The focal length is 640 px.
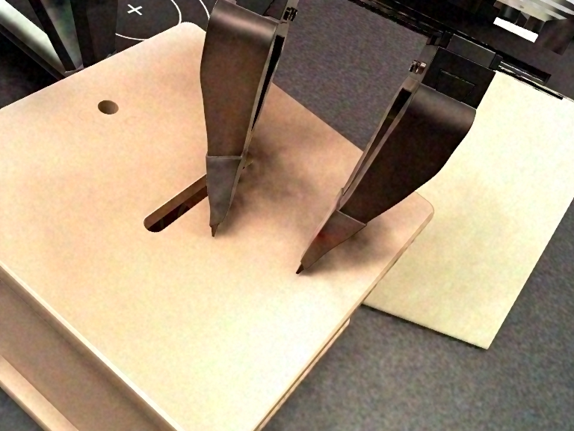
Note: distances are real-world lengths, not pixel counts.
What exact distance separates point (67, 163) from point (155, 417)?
0.326ft

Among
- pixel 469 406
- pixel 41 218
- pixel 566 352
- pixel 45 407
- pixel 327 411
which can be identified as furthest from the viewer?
pixel 566 352

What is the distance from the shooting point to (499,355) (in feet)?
1.253

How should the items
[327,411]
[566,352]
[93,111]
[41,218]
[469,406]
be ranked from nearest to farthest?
[41,218]
[93,111]
[327,411]
[469,406]
[566,352]

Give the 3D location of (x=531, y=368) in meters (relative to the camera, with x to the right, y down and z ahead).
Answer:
(0.147, 0.092, 0.383)

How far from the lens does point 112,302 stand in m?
0.206

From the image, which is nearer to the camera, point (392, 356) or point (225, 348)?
point (225, 348)

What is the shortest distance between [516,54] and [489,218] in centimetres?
17.5

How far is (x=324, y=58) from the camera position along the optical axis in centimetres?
51.0

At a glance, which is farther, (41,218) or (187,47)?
(187,47)

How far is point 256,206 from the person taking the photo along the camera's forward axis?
0.249m

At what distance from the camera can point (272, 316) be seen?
0.221 meters

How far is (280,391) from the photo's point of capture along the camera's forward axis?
205 millimetres

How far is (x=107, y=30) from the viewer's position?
0.296m

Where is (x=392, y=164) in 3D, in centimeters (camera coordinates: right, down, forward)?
(3.3, -1.6, 20.0)

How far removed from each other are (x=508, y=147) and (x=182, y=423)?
232 millimetres

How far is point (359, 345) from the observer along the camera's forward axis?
356mm

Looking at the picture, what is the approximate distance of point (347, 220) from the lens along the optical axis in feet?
0.704

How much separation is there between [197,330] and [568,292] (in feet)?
1.029

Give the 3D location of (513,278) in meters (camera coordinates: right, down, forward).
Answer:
(0.129, 0.036, 0.363)

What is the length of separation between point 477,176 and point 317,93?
174mm

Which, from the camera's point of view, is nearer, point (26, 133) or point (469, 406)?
point (26, 133)

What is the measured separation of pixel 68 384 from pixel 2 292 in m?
0.044
